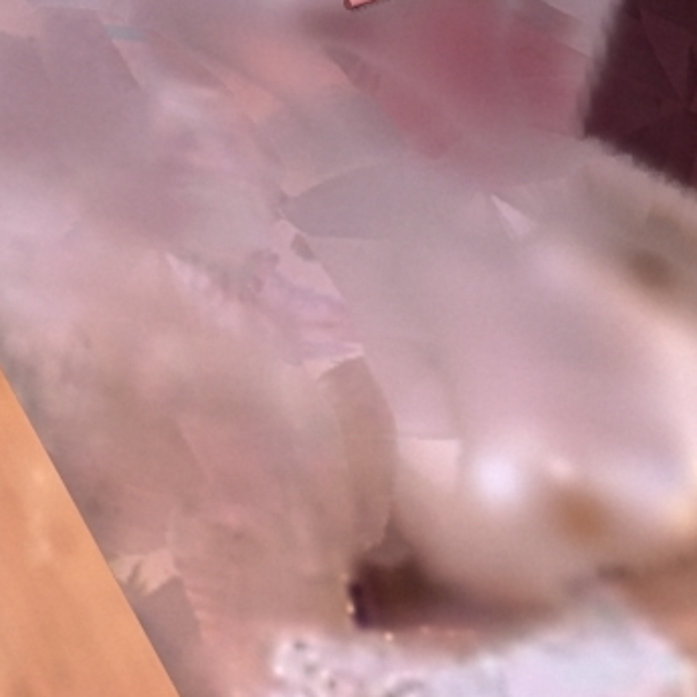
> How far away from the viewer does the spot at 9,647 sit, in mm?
238 millimeters
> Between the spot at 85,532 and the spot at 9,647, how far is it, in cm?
2.4 centimeters
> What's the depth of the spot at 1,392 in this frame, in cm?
26.2 centimeters
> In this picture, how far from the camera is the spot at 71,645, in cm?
24.2 centimeters
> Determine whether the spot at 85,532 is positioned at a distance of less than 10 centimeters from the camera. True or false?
false
